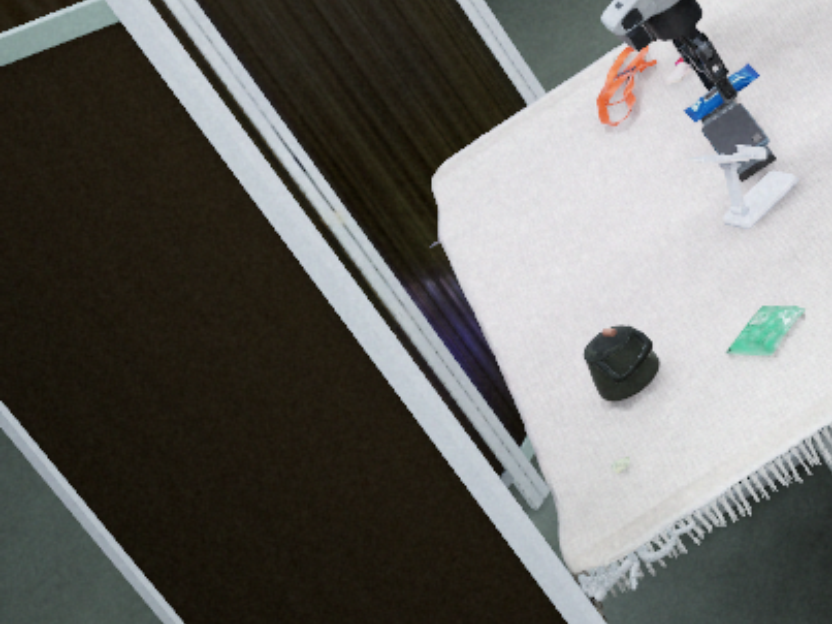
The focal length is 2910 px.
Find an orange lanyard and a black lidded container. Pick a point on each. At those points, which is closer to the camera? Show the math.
Orange lanyard: at (612, 75), depth ≈ 468.6 cm
Black lidded container: at (616, 372), depth ≈ 384.5 cm
Compare the depths: 384.5 < 468.6
Closer: black lidded container
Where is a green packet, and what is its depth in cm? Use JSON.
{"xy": [756, 335], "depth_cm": 379.4}
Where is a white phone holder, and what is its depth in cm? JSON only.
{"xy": [758, 195], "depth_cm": 409.4}
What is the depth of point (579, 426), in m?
3.882
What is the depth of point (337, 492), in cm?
330.2
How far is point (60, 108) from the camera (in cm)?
305.4
